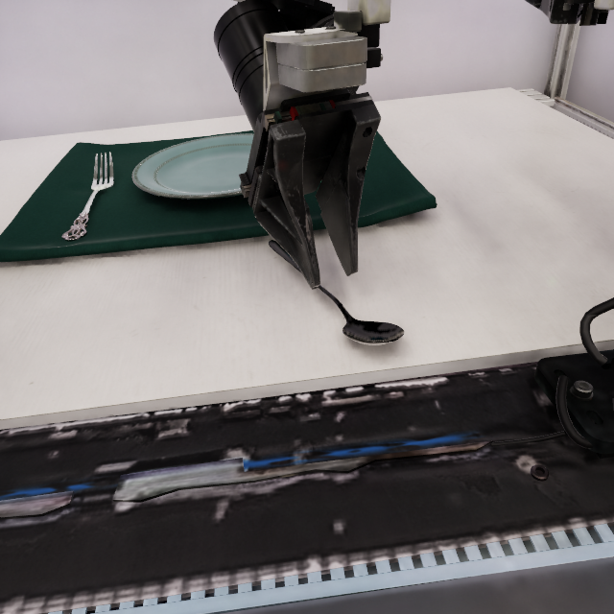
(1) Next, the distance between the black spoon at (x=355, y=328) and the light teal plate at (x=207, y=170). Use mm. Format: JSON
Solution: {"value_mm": 377}
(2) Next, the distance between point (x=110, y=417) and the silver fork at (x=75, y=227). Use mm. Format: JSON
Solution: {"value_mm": 306}
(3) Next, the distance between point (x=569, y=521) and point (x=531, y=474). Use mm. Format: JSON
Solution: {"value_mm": 28}
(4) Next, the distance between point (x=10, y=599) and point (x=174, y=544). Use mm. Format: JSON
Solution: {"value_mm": 77}
